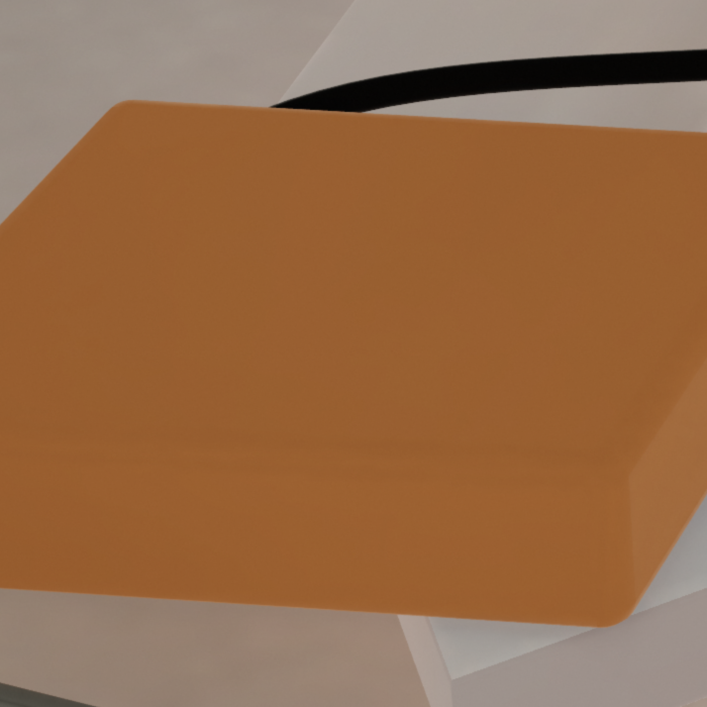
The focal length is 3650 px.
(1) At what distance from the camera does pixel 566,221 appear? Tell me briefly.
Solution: Around 21.2 in.
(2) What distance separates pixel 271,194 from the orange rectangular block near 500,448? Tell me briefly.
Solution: About 3.0 in apart.
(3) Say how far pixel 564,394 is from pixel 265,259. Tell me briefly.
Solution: They're about 2.3 in apart.
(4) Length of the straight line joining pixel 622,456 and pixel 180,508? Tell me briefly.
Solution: The distance is about 2.5 in.
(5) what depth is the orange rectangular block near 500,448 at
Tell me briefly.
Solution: I'd say 19.4 in.
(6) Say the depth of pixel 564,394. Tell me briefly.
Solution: Around 19.8 in.
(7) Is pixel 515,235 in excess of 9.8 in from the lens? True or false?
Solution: True
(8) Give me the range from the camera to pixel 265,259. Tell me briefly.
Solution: Somewhere near 21.1 in.
